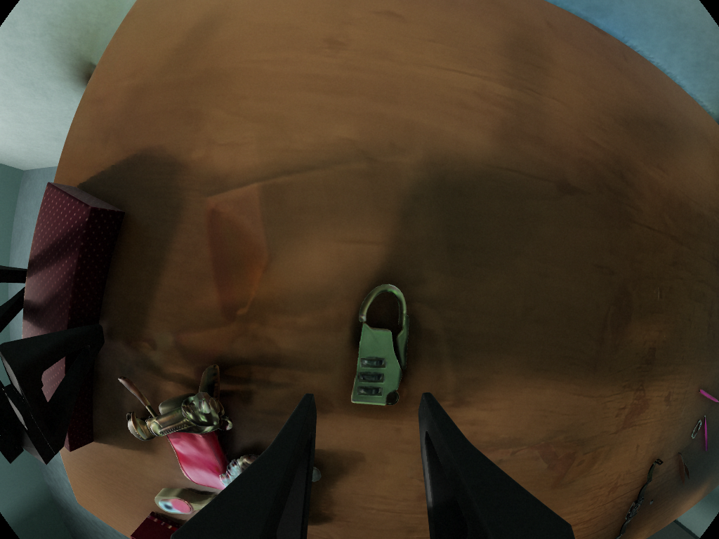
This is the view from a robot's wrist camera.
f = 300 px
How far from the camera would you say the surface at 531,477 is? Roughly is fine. 14 cm.
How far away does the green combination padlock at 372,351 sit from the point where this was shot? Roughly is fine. 13 cm.
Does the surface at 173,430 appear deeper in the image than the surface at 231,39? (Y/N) N.
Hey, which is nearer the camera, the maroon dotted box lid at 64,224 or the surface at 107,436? The maroon dotted box lid at 64,224.
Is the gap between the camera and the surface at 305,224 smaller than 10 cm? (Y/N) N.
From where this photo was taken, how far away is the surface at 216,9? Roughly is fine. 14 cm.
